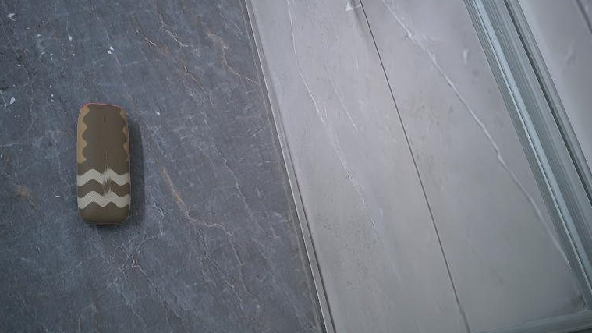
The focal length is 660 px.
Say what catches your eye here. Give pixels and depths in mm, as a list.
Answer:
- brown striped pouch (109, 178): 777 mm

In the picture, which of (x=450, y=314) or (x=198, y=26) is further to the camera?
(x=198, y=26)

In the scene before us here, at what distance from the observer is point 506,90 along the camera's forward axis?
0.56 metres

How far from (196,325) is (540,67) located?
0.48m

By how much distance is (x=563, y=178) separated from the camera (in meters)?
0.51

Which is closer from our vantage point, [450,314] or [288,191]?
[450,314]

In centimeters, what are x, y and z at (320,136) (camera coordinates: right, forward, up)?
(3.4, 89.9, 4.1)

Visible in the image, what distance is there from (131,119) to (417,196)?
38.6cm

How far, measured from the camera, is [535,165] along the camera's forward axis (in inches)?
21.14

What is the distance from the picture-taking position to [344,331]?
0.86m

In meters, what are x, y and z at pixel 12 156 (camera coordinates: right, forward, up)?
(-0.333, 0.776, 0.012)

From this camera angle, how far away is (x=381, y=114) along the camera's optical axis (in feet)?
2.57

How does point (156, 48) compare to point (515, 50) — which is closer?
point (515, 50)

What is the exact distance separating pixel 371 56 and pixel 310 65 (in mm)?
141

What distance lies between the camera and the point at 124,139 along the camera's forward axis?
811 mm

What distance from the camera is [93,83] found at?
86.2cm

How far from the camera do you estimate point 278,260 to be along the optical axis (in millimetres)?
862

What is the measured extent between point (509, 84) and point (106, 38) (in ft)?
1.85
